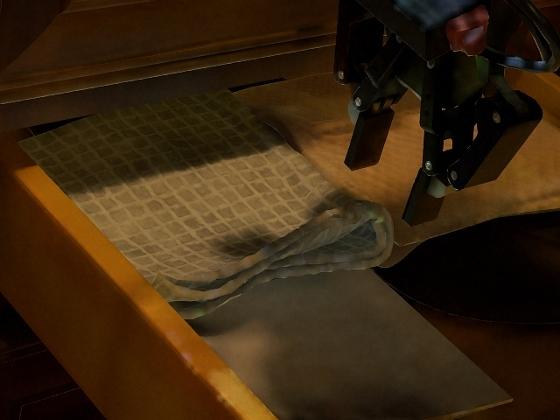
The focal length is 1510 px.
Can you see whether the point at (98, 383) or the point at (486, 48) is farther from the camera?
point at (98, 383)

dist the point at (122, 130) to the point at (283, 185) (centimeters)?
11.0

How far away does the point at (283, 185) sit from the point where this was shot (centimeters)?
97.0

